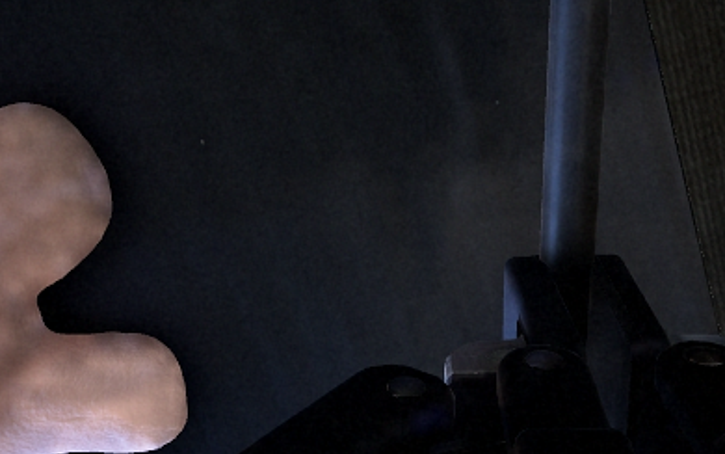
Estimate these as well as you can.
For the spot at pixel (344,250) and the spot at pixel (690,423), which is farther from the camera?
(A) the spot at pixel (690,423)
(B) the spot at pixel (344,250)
B
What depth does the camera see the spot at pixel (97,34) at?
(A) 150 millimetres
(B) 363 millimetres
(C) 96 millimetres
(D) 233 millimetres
D
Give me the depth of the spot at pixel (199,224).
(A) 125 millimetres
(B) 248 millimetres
B
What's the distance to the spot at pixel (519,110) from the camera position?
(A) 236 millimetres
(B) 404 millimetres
A
